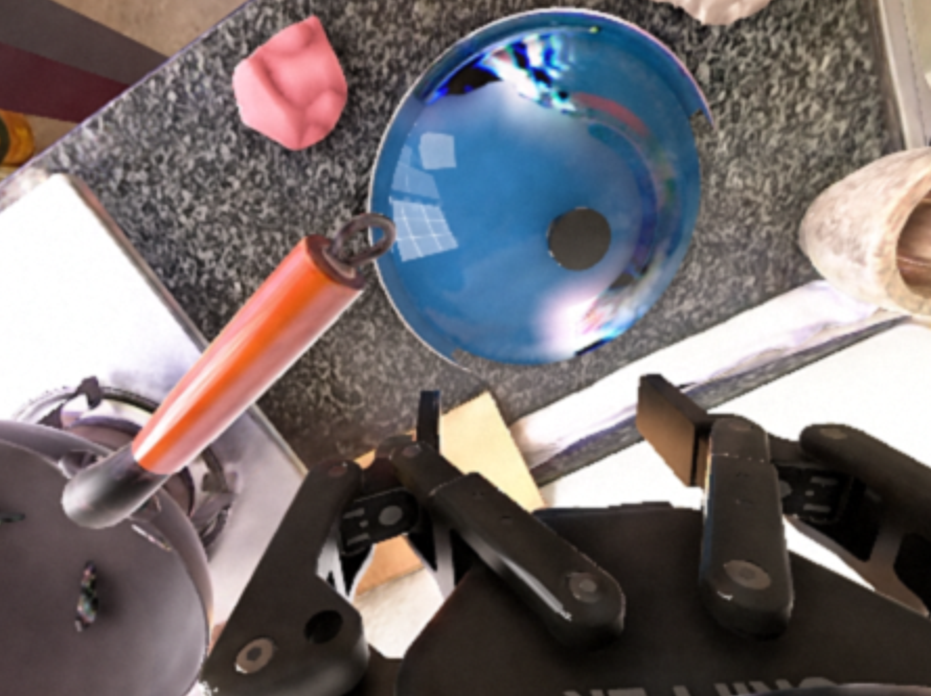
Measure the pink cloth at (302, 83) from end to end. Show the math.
True size ~ 9.2 cm
Endpoints: (240, 113), (340, 66)
Size in pixels = sqrt((340 - 240)**2 + (113 - 66)**2) = 110 px
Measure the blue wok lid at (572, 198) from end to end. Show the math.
True size ~ 29.8 cm
Endpoints: (374, 159), (696, 223)
Size in pixels = sqrt((696 - 374)**2 + (223 - 159)**2) = 328 px
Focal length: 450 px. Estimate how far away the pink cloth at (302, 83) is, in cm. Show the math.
Distance from the camera = focal length * true size / size in pixels = 450 * 9.2 / 110 = 37.6 cm
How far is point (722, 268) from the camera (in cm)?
44.7
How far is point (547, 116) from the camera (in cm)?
35.6
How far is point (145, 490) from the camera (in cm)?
24.0
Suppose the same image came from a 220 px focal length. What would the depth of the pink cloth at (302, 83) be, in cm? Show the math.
Distance from the camera = focal length * true size / size in pixels = 220 * 9.2 / 110 = 18.4 cm
